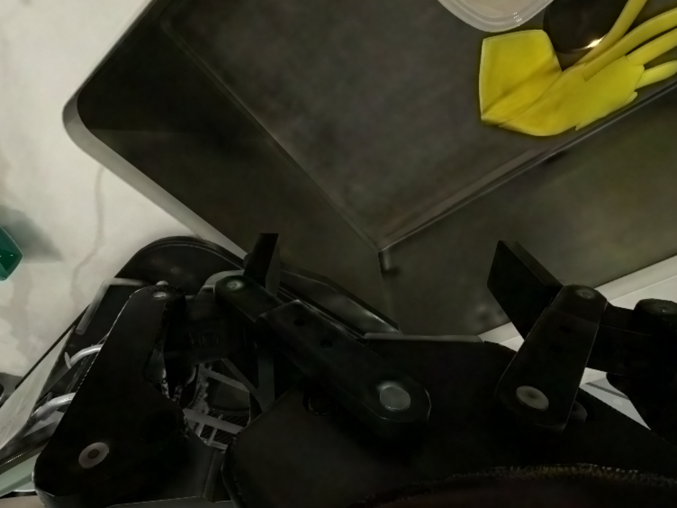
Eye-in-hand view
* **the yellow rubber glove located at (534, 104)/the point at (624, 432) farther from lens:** the yellow rubber glove located at (534, 104)
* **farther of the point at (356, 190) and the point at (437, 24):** the point at (356, 190)
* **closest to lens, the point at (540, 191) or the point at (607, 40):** the point at (607, 40)
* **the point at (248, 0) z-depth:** 393 millimetres
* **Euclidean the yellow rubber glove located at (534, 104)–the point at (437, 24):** 149 millimetres
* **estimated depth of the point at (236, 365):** 111 millimetres
